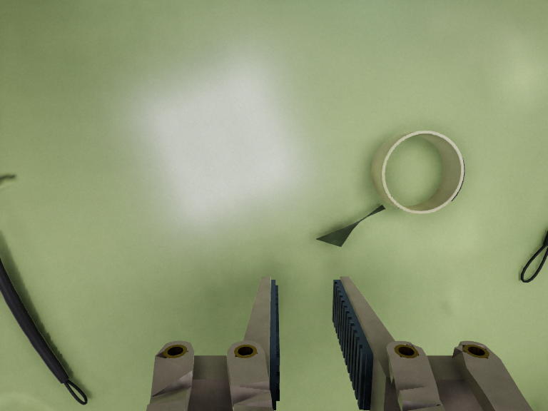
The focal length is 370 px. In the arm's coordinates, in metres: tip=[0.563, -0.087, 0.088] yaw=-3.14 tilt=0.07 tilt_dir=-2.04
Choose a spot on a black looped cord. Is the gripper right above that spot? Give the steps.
Black looped cord: pixel (546, 240)
Where the gripper would land: (294, 262)
Gap right in the picture: about 0.146 m
Gap up in the picture: about 0.013 m
Picture right, in the arm's axes = (cos(yaw), sin(yaw)) = (cos(-3.14), sin(-3.14)) = (-1.000, -0.002)
Picture up, in the arm's axes = (-sin(yaw), cos(yaw)) = (0.002, -1.000)
Move = gap right * picture right + gap up * picture up = 0.146 * (-1.000, -0.002) + 0.013 * (0.002, -1.000) = (-0.146, -0.013) m
Target = tip + move = (0.563, -0.087) + (-0.146, -0.013) = (0.417, -0.100) m
Length of the move = sqrt((-0.146)^2 + (-0.013)^2) = 0.147 m
Lined up (within 0.02 m)? 0.147 >= 0.02, so no
